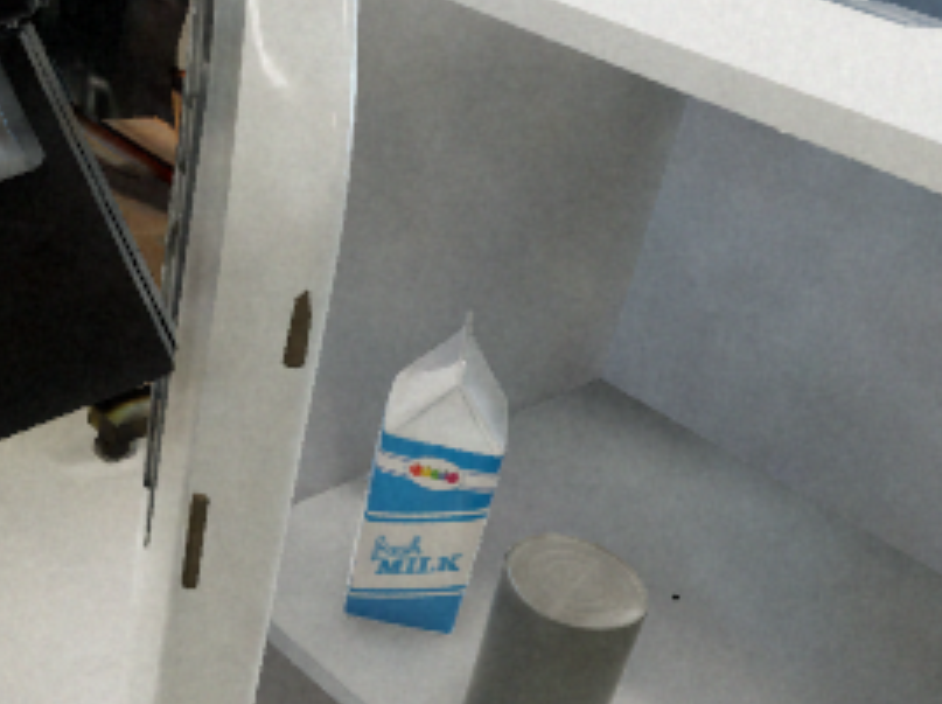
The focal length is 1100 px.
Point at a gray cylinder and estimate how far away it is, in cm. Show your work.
Position in the image: (593, 614)
Edges: (480, 638), (619, 684)
Size in the image = sqrt((619 - 480)^2 + (684 - 638)^2) = 146 px
True size: about 4.3 cm
Depth = focal length * true size / size in the image = 1100 * 4.3 / 146 = 32.4 cm
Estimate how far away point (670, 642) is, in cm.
40.6
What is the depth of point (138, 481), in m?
1.400
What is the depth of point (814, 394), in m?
0.516
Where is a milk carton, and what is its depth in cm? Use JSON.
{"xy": [425, 415], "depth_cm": 34.0}
